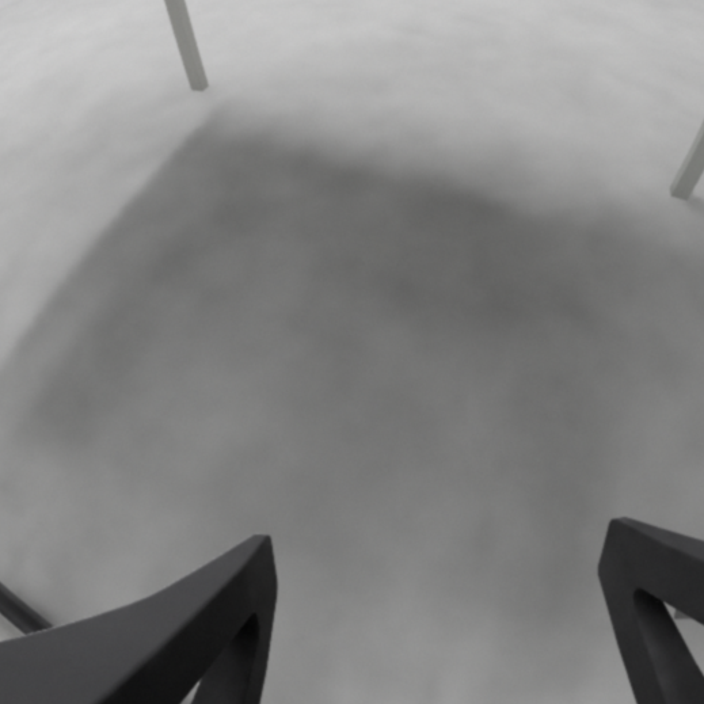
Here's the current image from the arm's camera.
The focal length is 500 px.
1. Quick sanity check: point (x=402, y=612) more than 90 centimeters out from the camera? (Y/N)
N
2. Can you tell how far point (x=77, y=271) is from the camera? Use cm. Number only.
84.9
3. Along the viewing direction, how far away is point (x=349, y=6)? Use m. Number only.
1.359
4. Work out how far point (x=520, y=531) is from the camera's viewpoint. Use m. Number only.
0.605
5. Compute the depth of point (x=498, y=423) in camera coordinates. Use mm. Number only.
679
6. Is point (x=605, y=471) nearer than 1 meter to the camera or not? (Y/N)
Y
